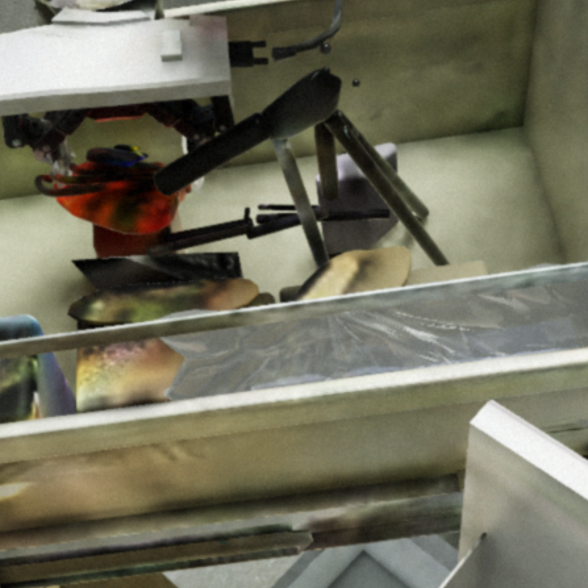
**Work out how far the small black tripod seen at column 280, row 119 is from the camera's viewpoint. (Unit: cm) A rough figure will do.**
63 centimetres or so.

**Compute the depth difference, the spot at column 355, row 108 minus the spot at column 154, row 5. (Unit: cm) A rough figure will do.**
Close to 23 centimetres.

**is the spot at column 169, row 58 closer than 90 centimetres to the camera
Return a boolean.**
true

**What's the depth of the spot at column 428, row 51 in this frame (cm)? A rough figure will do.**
82 centimetres, roughly.

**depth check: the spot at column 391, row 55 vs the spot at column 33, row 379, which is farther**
Probably the spot at column 391, row 55.

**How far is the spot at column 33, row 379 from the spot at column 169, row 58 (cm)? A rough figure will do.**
Best guess: 21 centimetres.

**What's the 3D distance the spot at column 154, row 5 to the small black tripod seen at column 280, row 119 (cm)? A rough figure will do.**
approx 10 centimetres

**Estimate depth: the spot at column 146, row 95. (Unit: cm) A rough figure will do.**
60 centimetres from the camera.

